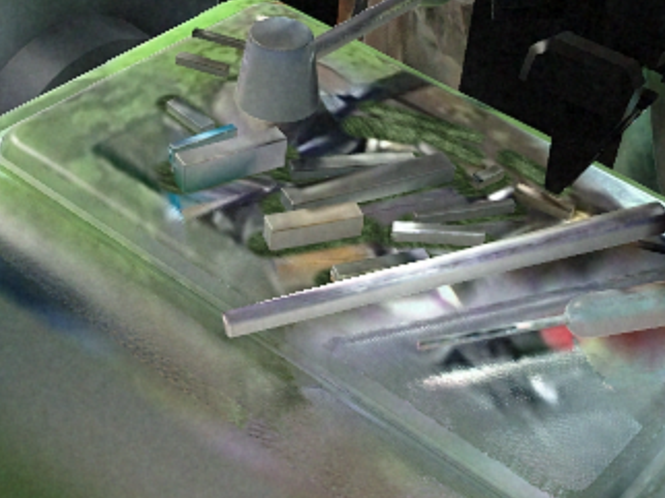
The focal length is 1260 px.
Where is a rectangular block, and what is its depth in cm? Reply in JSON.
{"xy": [211, 158], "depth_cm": 78.2}
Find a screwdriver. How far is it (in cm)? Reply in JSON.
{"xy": [655, 296], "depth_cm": 71.7}
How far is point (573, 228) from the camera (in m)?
0.761
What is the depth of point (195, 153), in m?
0.784
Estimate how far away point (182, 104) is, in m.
0.847
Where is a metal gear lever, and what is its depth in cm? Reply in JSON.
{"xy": [281, 94], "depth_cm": 84.0}
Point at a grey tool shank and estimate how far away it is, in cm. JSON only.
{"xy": [321, 168], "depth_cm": 80.7}
